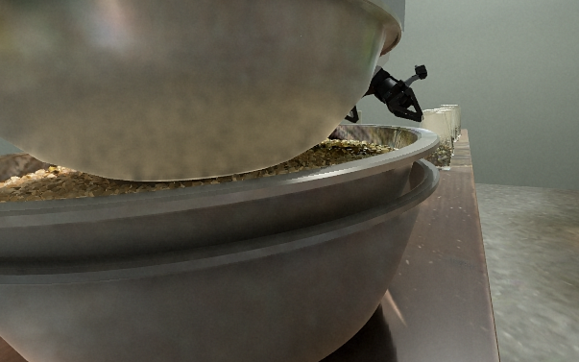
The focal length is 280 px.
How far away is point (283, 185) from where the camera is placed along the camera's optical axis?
0.085 metres

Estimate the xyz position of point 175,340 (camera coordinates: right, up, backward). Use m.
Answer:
(-0.042, -0.059, -0.107)

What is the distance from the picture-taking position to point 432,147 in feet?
0.444

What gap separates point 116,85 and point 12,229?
0.057 m

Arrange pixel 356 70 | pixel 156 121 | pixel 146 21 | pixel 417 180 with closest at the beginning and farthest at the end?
pixel 146 21 → pixel 156 121 → pixel 356 70 → pixel 417 180

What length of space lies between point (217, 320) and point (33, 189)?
0.525 ft

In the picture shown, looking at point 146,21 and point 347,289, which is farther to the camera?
point 347,289

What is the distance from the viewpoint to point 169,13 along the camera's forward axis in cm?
9.4

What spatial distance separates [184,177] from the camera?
16.8 centimetres

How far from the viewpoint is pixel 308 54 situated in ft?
0.398

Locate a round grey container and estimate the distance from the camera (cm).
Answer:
(232, 341), 11.3 cm

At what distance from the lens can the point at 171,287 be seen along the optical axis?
3.76 inches

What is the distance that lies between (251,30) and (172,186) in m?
0.098

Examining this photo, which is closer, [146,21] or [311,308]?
[146,21]

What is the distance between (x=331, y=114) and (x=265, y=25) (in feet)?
0.244

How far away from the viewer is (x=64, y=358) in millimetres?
116

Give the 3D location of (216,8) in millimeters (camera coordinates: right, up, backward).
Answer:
(-25, 61, -97)

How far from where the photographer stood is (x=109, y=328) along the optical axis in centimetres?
10.2
